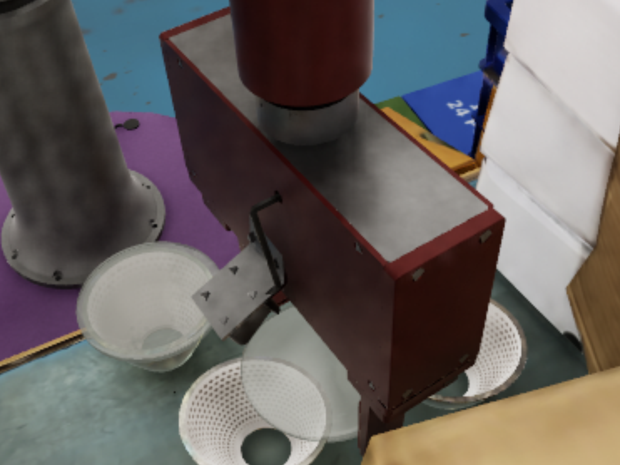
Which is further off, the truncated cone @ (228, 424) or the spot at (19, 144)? spot at (19, 144)
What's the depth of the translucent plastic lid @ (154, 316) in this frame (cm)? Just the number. 44
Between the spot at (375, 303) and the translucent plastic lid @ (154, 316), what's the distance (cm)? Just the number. 21
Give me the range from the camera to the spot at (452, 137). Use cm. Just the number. 156
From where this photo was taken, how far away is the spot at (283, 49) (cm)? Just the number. 24
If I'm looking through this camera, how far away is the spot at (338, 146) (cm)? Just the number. 28
